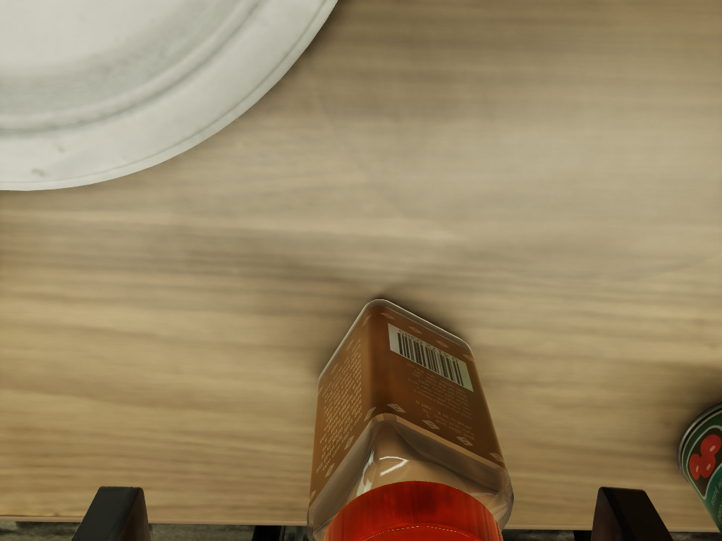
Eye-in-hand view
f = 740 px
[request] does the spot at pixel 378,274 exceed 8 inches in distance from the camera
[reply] yes
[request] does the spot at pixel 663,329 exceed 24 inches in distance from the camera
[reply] no
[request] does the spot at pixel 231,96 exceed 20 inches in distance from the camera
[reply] no
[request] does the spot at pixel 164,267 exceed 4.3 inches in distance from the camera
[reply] yes
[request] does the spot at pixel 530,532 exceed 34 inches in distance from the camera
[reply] yes
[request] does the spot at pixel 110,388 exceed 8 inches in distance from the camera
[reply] yes
